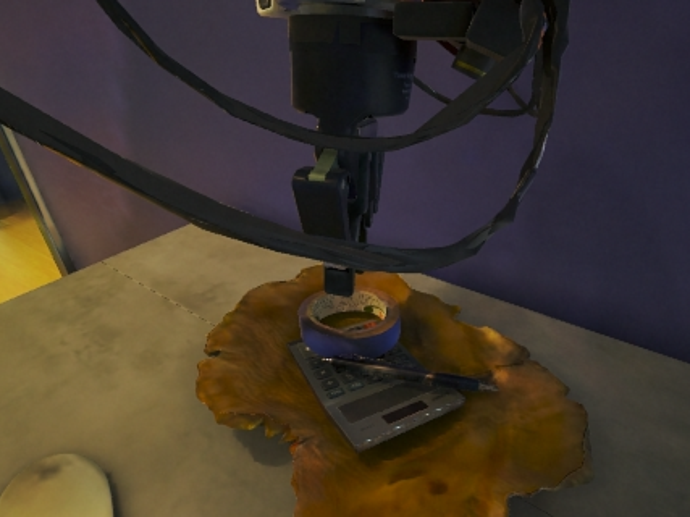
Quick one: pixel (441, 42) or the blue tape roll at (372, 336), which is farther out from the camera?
The blue tape roll at (372, 336) lies farther out.

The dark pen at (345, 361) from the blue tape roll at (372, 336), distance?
Around 3.1 centimeters, point to point.

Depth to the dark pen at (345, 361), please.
Estimated at 32.6 centimeters.

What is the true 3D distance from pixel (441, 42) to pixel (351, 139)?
They're about 12.0 centimeters apart.

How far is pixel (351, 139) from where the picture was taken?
Its depth is about 12.1 centimeters.

